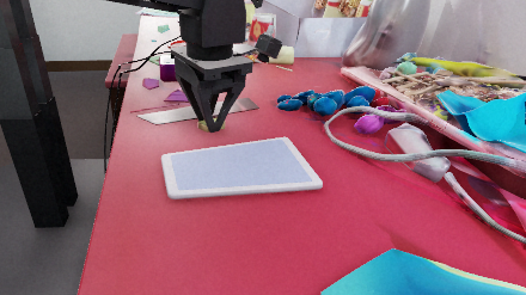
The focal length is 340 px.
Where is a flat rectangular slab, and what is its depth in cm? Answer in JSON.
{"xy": [246, 174], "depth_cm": 36.0}
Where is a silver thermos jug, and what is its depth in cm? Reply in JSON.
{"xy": [377, 47], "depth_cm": 65.5}
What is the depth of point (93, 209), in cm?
106.1
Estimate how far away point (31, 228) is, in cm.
98.3
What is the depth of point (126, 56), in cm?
165.6
